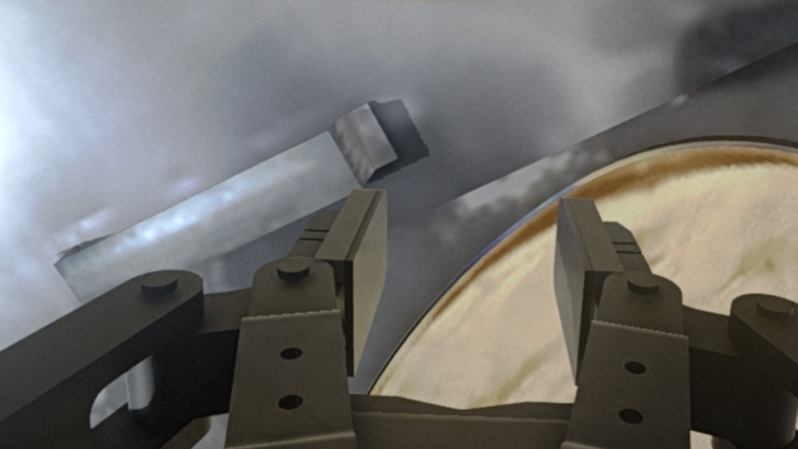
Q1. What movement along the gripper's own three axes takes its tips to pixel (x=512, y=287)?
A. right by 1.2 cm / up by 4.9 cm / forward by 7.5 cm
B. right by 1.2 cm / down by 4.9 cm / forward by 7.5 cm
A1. B.

